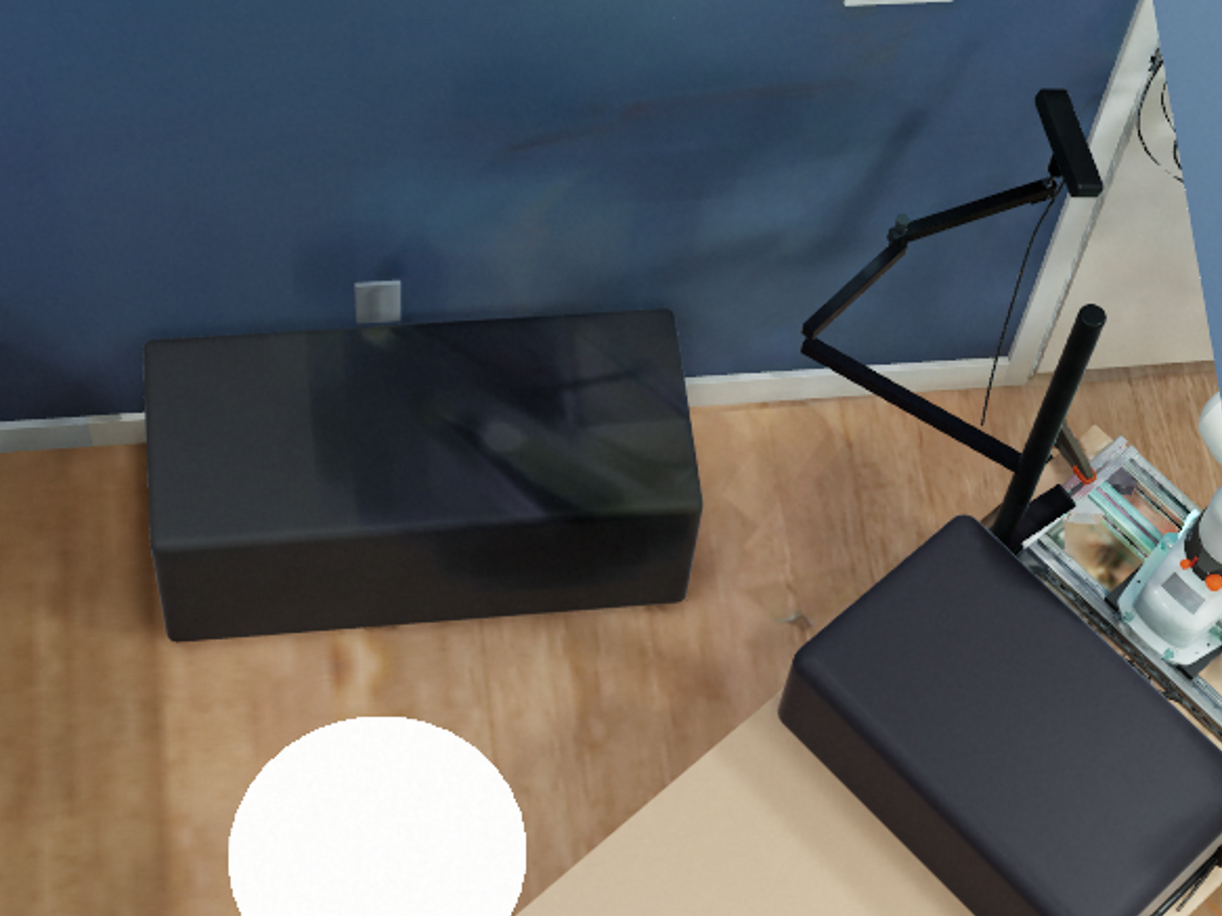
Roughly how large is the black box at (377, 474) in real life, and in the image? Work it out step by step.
Actual size: about 87.4 cm
Endpoints: (149, 492), (695, 450)
Size in pixels = sqrt((695 - 149)^2 + (492 - 450)^2) = 548 px
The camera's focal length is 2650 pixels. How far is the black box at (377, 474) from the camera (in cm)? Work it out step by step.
Depth = focal length * actual size / size in pixels = 2650 * 87.4 / 548 = 422.6 cm
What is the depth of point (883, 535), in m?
4.686
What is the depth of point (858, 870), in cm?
360.2
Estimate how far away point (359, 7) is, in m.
3.686
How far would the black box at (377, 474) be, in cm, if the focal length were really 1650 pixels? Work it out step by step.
Depth = focal length * actual size / size in pixels = 1650 * 87.4 / 548 = 263.2 cm
